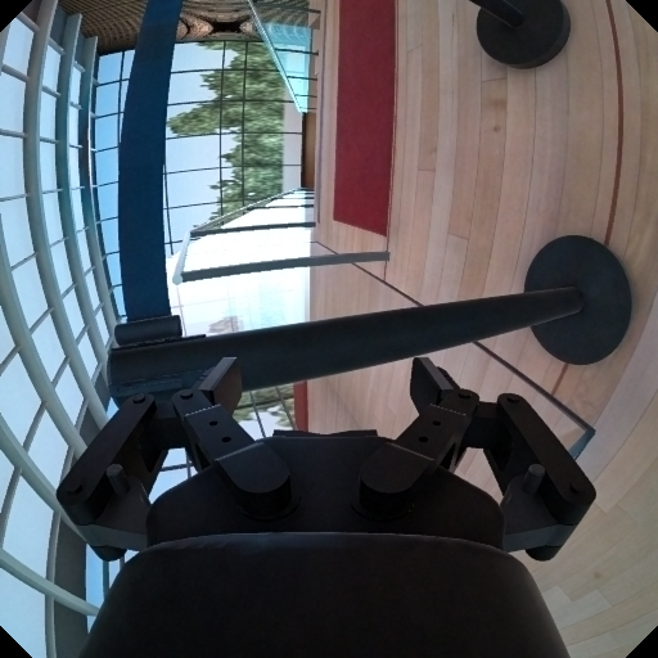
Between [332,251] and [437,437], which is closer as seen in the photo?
[437,437]

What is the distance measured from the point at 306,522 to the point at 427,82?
4.289 feet

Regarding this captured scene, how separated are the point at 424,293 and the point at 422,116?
2.345 feet

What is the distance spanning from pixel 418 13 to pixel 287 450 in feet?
4.938

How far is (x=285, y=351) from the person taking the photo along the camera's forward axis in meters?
0.285

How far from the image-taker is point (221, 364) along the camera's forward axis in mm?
132

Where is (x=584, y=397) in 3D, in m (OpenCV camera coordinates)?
(0.660, 0.178, 0.581)

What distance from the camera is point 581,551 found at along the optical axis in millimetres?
517

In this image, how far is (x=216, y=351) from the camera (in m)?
0.265

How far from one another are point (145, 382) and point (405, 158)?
123.7 cm

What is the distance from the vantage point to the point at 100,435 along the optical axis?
7.2cm

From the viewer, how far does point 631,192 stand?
1.238ft

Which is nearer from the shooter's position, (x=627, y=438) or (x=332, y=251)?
(x=627, y=438)

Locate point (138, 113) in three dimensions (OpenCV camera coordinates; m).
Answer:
(-0.193, -0.218, 0.211)

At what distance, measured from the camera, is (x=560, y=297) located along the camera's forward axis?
0.483 metres

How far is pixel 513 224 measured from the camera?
2.374ft

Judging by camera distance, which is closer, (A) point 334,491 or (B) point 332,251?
(A) point 334,491
